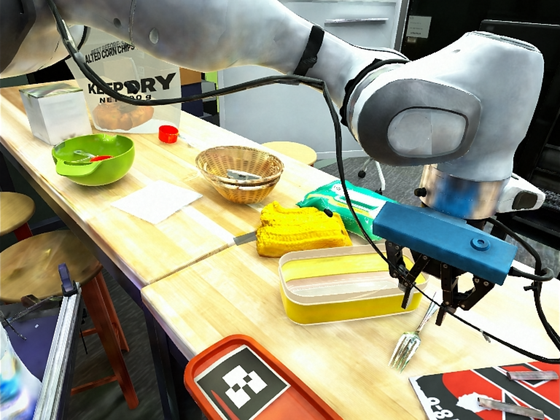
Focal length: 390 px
In terms of distance to the camera, which is greater: the white paper napkin at (146, 203) or the metal fork at (415, 337)?
Answer:
the white paper napkin
Find the depth of the white box at (56, 107).
Answer:
45.2in
Compute the norm of the vector from the metal fork at (415, 337) to the white box at (56, 107).
Answer:
45.3in
What's the distance from my viewpoint to the green bowl at (65, 154)?
Answer:
39.0in
Say the depth of the wicker basket at (237, 191).
Answer:
34.2in
